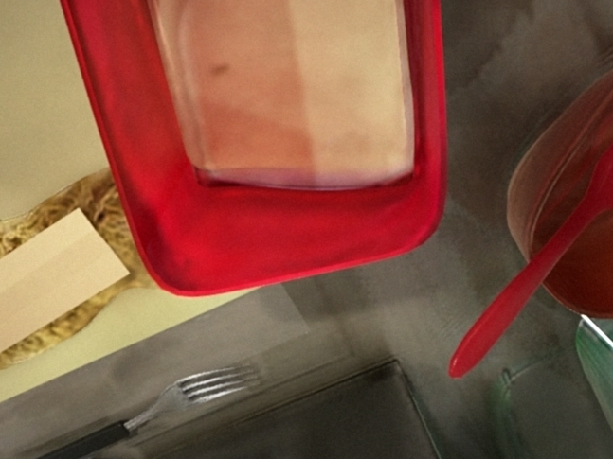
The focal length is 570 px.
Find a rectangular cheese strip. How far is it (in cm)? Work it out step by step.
Position in the image: (9, 306)
Edge pixels: (13, 249), (57, 317)
Span in the image = √((57 − 13)² + (317 − 249)²) = 81 px
True span ≈ 4.8 cm
Distance from the camera = focal length × true span / span in the image = 570 × 4.8 / 81 = 33.8 cm
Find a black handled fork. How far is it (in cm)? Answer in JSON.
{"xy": [181, 398], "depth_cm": 39.0}
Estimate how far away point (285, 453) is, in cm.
35.5
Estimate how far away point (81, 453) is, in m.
0.392
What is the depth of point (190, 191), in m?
0.279
